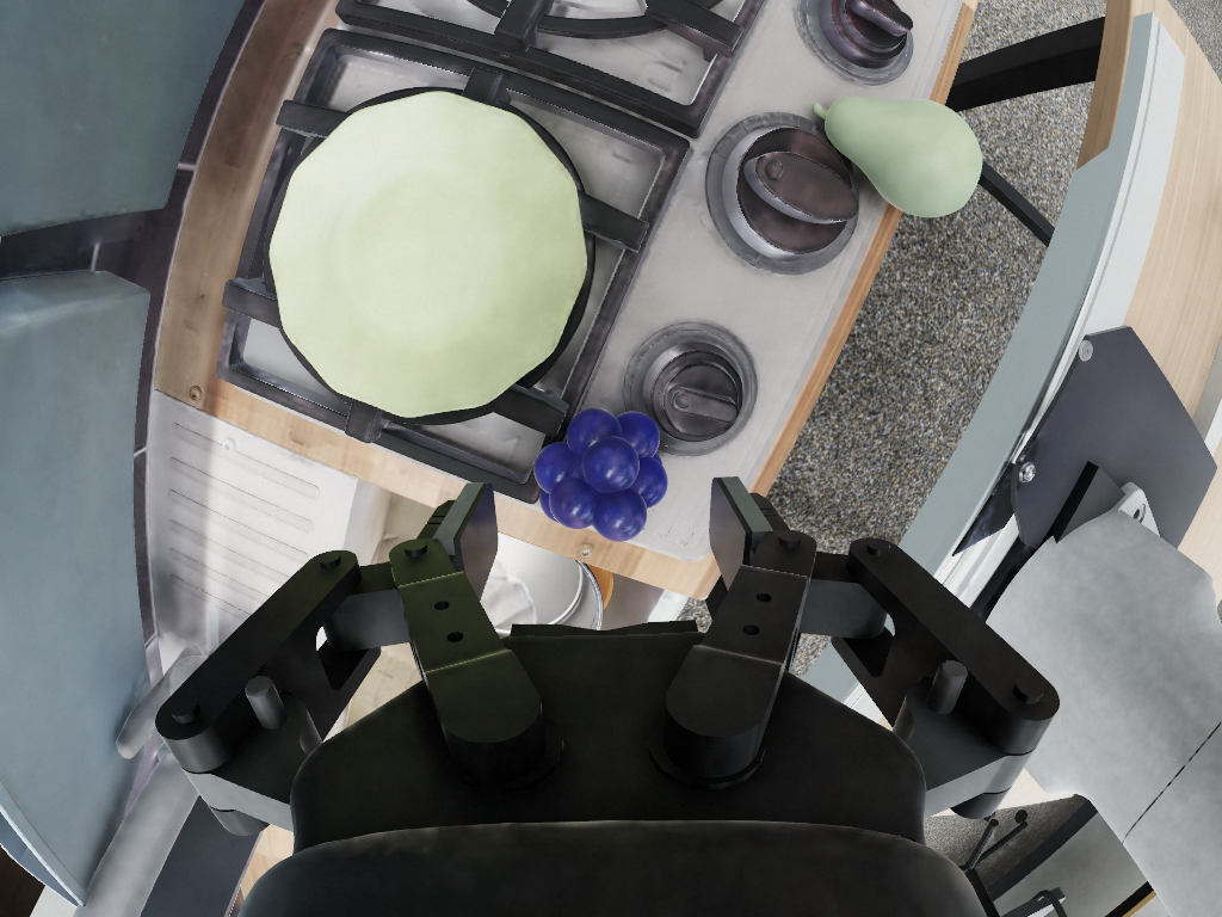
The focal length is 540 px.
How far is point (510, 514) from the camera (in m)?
0.218
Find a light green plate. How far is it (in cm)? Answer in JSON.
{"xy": [377, 269], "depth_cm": 14.9}
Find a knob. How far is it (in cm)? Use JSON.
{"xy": [775, 208], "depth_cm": 15.9}
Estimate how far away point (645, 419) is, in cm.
17.4
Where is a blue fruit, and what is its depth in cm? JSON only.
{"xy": [602, 448], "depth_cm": 16.1}
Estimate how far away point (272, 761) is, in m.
0.060
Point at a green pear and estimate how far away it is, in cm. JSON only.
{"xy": [933, 162], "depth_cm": 12.9}
